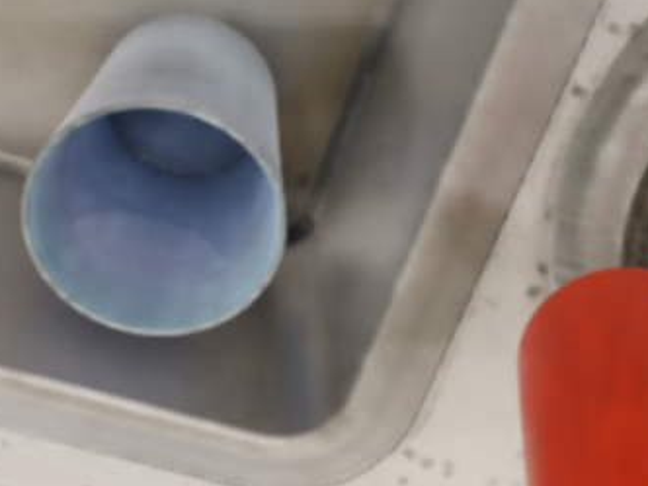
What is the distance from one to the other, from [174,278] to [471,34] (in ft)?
0.263

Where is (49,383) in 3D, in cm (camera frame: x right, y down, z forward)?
(-5.3, 2.7, 27.1)

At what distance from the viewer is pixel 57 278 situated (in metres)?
0.265

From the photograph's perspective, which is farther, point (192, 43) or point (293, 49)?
point (293, 49)

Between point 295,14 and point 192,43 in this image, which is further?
point 295,14

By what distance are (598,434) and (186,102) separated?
111 mm

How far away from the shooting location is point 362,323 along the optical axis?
0.901 ft

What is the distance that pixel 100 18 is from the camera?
12.11 inches

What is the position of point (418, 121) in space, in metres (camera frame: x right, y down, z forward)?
(0.019, -0.024, 0.270)

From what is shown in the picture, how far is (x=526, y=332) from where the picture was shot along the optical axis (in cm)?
21.5

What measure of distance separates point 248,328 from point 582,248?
0.286 ft

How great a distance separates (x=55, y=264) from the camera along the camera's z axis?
0.267 m

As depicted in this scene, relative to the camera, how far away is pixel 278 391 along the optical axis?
0.947ft

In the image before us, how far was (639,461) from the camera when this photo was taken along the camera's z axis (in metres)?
0.159

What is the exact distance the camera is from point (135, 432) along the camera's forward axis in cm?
27.6

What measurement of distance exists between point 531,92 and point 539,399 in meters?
0.071

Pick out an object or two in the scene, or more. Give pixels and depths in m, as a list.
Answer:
- light blue cup (161,149): 0.320 m
